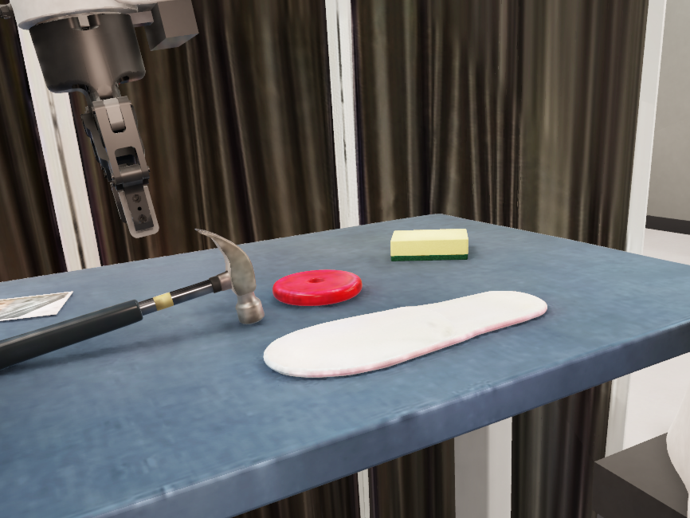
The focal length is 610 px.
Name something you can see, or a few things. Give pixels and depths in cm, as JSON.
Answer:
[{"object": "red round disc", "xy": [323, 290], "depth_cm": 62.1}, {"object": "white shoe insole", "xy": [366, 340], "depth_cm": 48.7}, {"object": "yellow sponge", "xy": [411, 245], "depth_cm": 77.4}]

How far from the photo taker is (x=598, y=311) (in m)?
0.56

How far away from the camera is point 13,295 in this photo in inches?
28.98

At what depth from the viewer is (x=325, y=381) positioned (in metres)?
0.45

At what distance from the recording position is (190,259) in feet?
2.84

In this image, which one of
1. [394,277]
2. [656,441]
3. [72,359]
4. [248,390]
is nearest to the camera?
[656,441]

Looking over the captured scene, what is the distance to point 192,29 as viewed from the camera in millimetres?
473

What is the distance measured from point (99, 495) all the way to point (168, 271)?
500 millimetres

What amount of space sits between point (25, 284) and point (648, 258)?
30.10 inches

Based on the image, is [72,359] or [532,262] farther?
[532,262]

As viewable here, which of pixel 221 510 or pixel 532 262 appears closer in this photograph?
pixel 221 510

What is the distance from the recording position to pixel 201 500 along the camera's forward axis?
337mm

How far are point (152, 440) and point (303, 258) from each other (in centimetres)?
46.6

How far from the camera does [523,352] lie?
18.73 inches

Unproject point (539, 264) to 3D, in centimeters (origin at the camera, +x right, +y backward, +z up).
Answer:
(22.9, -72.3, -0.7)

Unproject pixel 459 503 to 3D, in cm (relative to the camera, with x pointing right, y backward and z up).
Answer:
(18.1, -95.9, -38.6)

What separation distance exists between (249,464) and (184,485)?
0.04 metres

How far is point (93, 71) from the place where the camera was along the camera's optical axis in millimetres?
457
